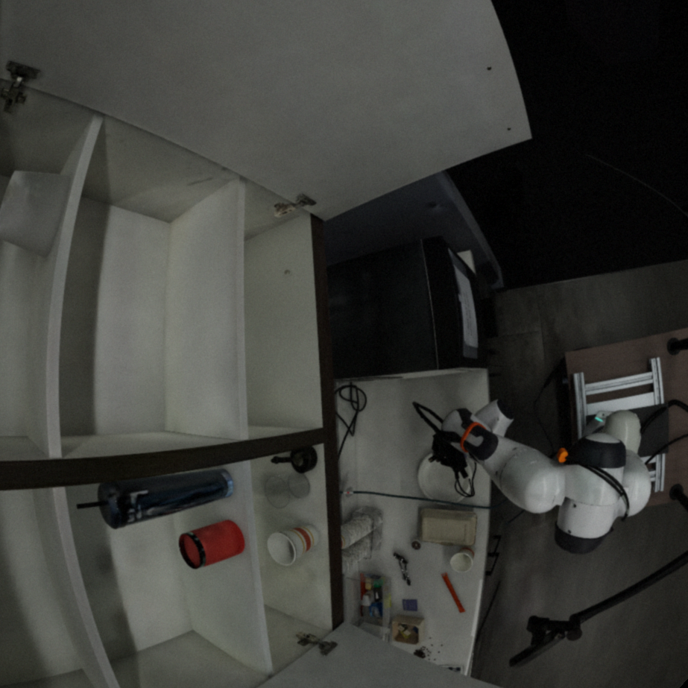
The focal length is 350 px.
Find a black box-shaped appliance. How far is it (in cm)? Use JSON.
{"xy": [436, 310], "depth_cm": 89.3}
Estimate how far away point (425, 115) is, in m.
0.561
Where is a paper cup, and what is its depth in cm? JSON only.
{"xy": [285, 546], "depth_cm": 77.8}
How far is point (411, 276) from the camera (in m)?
0.943
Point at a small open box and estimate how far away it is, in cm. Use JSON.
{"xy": [418, 639], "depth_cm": 114.0}
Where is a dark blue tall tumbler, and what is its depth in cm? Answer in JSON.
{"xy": [203, 490], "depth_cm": 57.9}
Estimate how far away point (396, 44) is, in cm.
39.8
